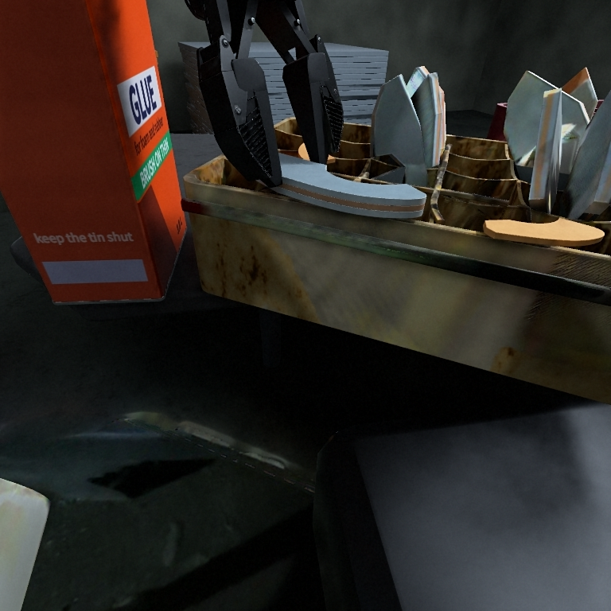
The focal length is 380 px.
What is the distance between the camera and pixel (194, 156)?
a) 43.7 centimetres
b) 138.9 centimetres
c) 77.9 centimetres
c
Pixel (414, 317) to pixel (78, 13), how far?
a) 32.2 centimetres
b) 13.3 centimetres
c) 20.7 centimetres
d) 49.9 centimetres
a
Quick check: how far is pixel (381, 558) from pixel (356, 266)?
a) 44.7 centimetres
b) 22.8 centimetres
b
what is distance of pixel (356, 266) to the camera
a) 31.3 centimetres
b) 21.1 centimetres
a
